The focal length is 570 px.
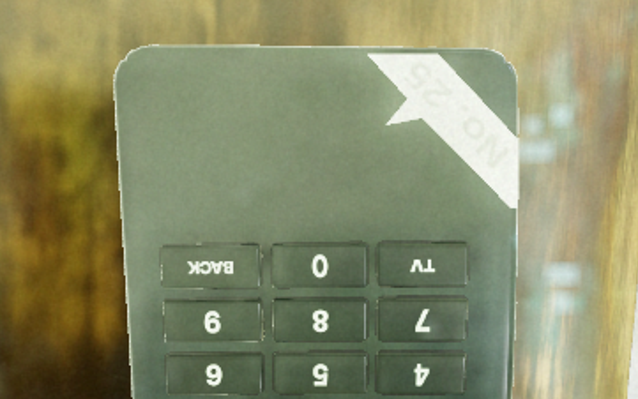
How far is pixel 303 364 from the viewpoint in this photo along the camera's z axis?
0.077 meters

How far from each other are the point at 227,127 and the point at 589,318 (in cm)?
24.8

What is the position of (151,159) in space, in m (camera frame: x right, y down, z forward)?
(-0.021, -0.005, 0.075)

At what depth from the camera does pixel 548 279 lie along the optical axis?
9.11 inches

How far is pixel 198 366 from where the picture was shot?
78 millimetres

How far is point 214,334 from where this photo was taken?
0.077 meters

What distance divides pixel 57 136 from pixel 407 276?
6.7 cm

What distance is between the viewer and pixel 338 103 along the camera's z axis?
72mm

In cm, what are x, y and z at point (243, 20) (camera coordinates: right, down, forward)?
(-1.6, -3.9, 12.4)

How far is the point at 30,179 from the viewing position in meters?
0.101

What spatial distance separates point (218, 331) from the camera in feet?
0.252

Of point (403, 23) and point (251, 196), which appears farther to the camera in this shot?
point (403, 23)

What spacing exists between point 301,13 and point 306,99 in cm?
6.9

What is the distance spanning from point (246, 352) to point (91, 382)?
0.161 ft

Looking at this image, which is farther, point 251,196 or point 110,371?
point 110,371

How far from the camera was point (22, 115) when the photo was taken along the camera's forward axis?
99 millimetres
